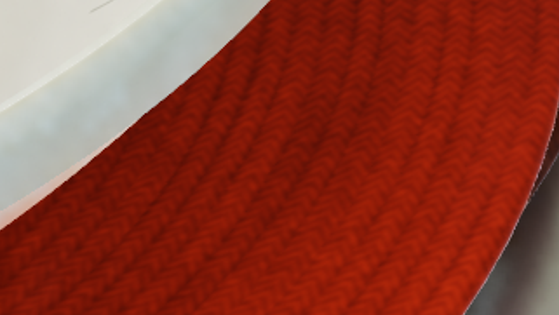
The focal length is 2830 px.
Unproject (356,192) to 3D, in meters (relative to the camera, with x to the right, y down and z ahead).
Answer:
(0.012, 0.006, 0.452)

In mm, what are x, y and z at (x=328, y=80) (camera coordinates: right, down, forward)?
(8, -13, 476)

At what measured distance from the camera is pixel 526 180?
1.477 ft

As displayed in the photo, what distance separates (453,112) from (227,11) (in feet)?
0.290

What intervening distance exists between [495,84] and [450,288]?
0.051m

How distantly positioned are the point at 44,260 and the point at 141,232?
16 millimetres

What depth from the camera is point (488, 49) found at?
478mm

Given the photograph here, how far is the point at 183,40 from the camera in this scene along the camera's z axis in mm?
379

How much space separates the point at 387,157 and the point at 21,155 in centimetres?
10.7

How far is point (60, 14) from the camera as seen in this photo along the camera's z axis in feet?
1.586

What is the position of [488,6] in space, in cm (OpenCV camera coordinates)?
(3.6, -2.6, 48.8)

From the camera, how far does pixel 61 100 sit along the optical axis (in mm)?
364

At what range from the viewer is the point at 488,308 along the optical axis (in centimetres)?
44.6

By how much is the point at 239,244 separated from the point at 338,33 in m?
0.057

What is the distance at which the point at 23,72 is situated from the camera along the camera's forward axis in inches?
18.64

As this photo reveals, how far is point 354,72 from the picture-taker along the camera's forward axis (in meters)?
0.477

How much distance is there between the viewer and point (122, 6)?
0.470 meters
